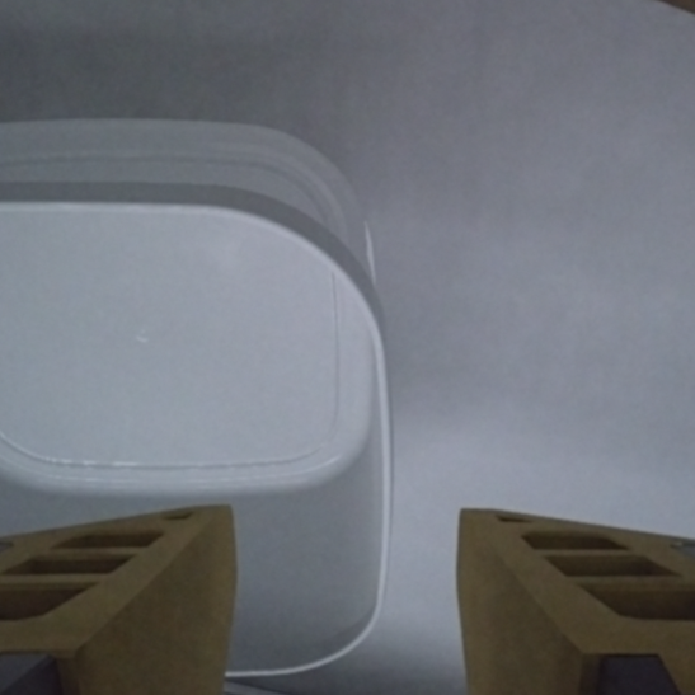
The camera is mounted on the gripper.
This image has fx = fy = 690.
Now find how far the spot at column 186, row 599 is from the spot at column 661, row 563. Give it in mm. -> 49
the camera and the spot at column 461, row 557 less than 63 mm apart? -> No.
Estimate how far from the lens the spot at column 61, row 641 is. Give it in mm. -> 46
Give the depth of the spot at column 661, row 563 relative to the camera. Give it in mm. -> 67
Tell me how far into the scene the spot at column 200, row 630 sits, measured from the camera. Give it in mm. -> 81
